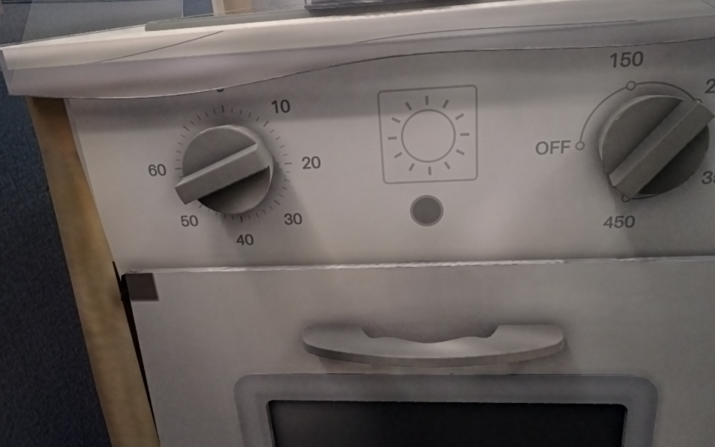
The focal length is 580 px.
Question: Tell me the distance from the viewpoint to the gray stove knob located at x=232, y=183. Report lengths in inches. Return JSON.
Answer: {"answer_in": 10.5}

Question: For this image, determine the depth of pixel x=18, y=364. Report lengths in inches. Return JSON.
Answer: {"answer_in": 17.9}

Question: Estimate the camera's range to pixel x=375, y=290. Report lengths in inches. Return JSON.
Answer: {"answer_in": 11.5}

